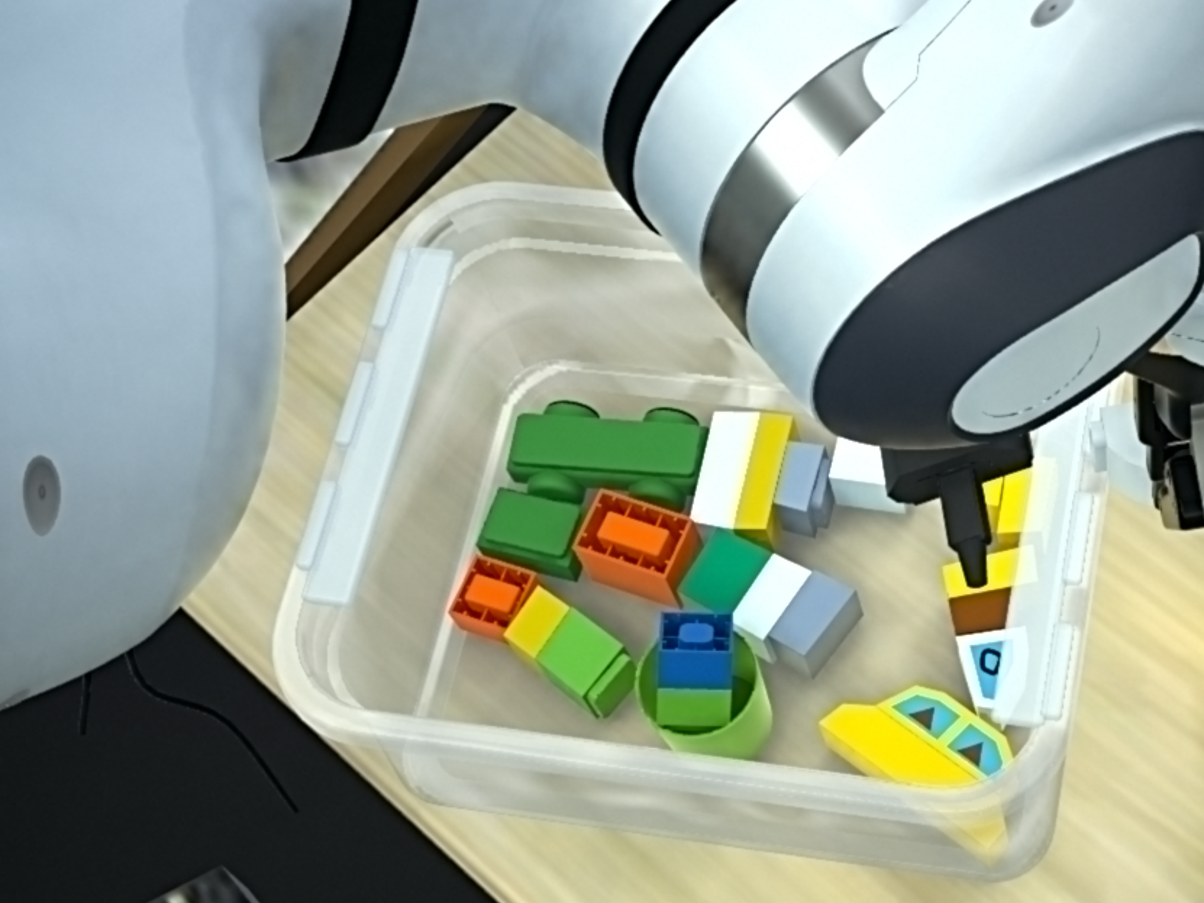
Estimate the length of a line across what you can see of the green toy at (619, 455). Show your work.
Real size ≈ 9.3 cm
Edge pixels: (511, 446), (702, 463)
Size in pixels = √((702 − 511)² + (463 − 446)²) = 192 px
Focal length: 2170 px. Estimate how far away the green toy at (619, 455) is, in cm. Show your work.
Distance = focal length × real size ÷ size in pixels = 2170 × 9.3 ÷ 192 = 105.1 cm
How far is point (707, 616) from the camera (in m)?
0.953
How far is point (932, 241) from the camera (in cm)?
46.5
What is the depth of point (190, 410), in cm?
33.7
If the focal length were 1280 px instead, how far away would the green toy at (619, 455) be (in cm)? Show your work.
Distance = focal length × real size ÷ size in pixels = 1280 × 9.3 ÷ 192 = 62.0 cm
